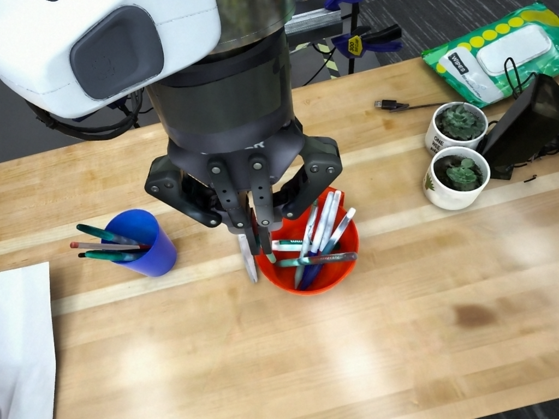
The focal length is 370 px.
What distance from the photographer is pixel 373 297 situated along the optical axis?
51.7 cm

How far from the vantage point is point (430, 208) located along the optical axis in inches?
22.32

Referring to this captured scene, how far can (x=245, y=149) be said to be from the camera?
0.216 m

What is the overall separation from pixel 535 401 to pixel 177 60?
21.41 inches

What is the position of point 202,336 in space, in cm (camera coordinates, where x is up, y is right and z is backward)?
(-18.1, -10.9, -52.1)

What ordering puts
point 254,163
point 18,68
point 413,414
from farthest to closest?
point 413,414, point 254,163, point 18,68

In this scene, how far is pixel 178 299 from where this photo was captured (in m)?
0.549

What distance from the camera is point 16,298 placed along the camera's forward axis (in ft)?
1.823

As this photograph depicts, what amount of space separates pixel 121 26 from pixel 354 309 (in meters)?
0.470

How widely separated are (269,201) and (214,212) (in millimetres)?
43

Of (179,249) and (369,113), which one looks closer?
(179,249)

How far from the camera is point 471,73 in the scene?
64.8 cm

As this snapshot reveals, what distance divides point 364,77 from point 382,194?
25.8cm

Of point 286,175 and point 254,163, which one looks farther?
point 286,175

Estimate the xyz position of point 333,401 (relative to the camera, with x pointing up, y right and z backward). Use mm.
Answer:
(-245, 69, -465)

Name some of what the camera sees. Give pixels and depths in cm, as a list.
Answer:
- white plant pot (457, 166): 55.1 cm

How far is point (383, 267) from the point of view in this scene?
0.534 metres

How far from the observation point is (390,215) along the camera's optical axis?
1.869 feet
